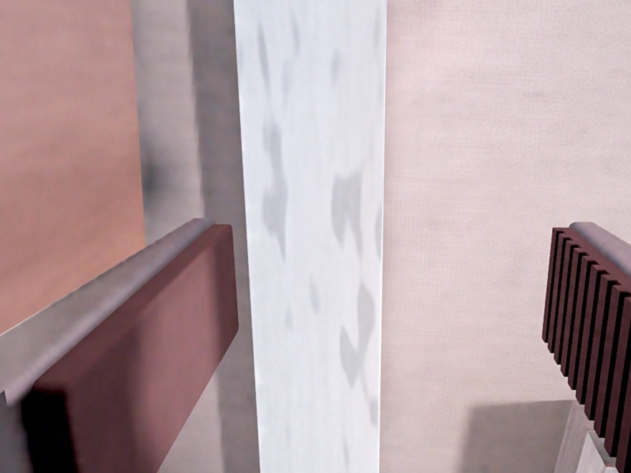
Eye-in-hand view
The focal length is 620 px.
Horizontal alignment with the surface at [282, 215] requires moving which way, left or right? Answer: left
How far is the wooden strip seen at [573, 423] from where the picture was taken in cm? Answer: 22.7 centimeters
In the hand cam, gripper up or down to aim squarely at the wooden strip seen at [573, 423]? Answer: down
